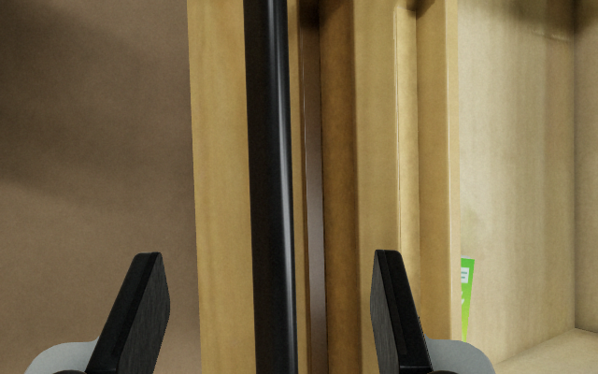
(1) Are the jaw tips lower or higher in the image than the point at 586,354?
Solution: Higher.
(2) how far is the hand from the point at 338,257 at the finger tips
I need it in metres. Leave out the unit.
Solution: 0.058
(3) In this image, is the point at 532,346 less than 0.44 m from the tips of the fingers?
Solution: Yes.
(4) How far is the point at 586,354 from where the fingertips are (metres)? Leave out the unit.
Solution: 0.310
